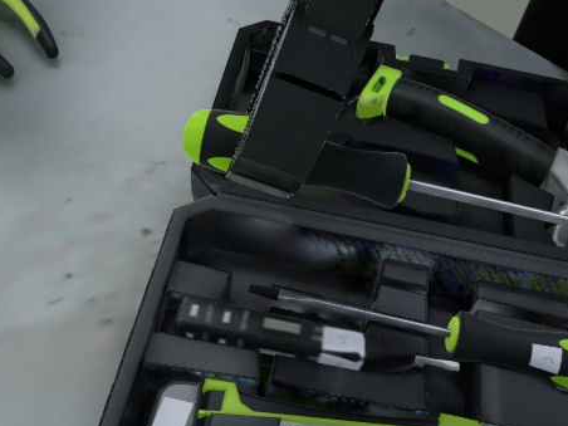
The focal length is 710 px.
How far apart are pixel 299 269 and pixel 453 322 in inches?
3.30

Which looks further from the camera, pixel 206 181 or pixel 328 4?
pixel 206 181

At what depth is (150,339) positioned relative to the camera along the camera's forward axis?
1.008 ft

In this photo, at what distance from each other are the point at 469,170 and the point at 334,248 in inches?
4.91

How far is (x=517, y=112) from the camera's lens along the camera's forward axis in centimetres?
44.5

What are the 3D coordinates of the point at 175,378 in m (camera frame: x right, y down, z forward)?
(-0.047, 0.072, 0.309)

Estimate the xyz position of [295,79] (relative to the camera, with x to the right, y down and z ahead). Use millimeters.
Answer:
(4, -42, 221)

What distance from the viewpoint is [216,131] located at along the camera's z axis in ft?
0.930

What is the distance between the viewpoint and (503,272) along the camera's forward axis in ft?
1.160

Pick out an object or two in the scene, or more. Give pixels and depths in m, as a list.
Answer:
- black voltage tester (328, 343): 0.315 m

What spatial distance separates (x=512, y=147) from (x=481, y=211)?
4.2 cm

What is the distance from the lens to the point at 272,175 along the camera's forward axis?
25.5 centimetres

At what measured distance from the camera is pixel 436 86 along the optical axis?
451 millimetres

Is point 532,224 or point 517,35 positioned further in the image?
point 517,35

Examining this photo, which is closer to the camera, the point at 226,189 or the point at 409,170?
the point at 409,170

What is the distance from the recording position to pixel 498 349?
327 millimetres

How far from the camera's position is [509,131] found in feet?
1.388

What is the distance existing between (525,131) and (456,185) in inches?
2.44
